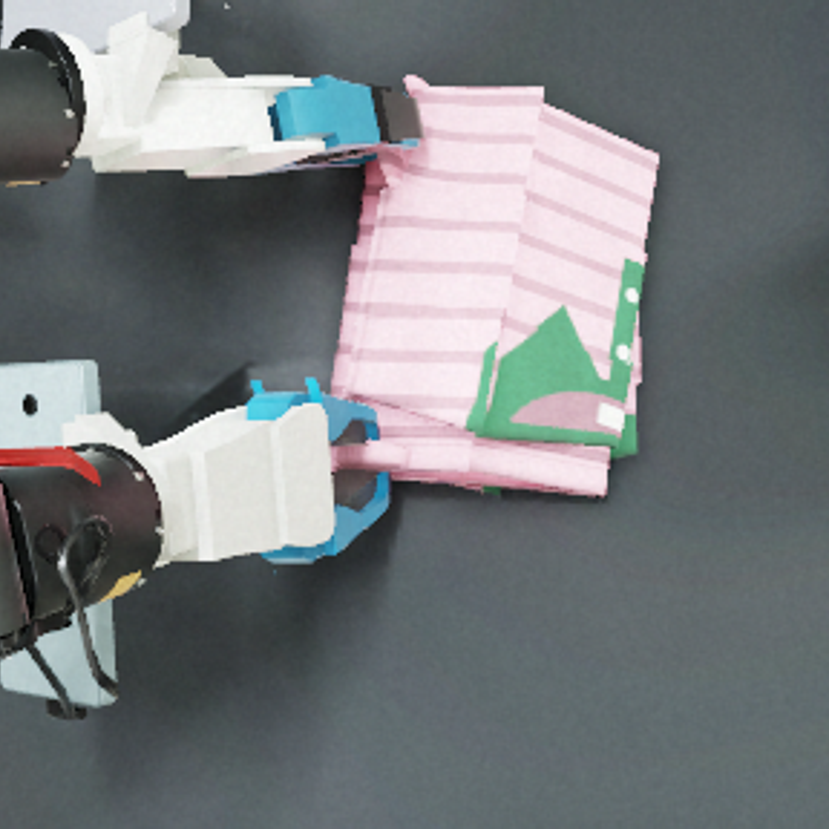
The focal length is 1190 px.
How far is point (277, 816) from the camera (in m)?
0.634
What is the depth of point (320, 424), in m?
0.573
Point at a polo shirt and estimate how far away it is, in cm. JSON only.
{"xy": [539, 292], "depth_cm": 66.9}
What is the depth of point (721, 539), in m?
0.673
